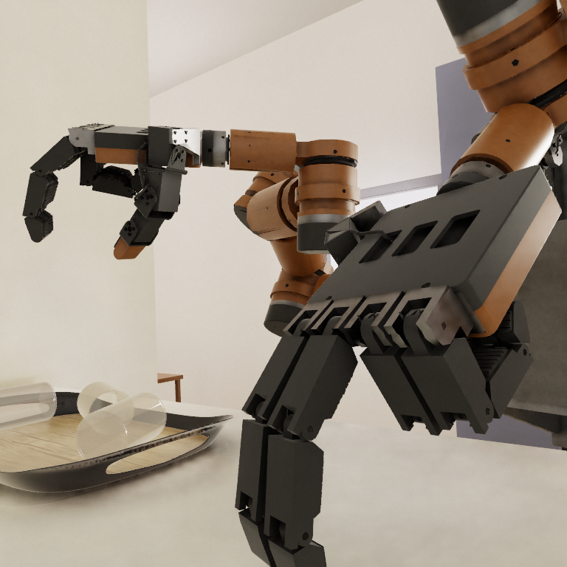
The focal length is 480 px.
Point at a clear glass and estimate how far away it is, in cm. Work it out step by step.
Position in the image: (27, 407)
Endpoints: (23, 384), (29, 423)
Apparent size = √((29 - 23)² + (423 - 384)²) = 39 px
Real size ≈ 6.4 cm
Distance from the camera = focal length · real size / apparent size = 480 · 6.4 / 39 = 78.8 cm
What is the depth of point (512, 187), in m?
0.283
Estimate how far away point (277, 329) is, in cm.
109.8
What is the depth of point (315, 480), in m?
0.248
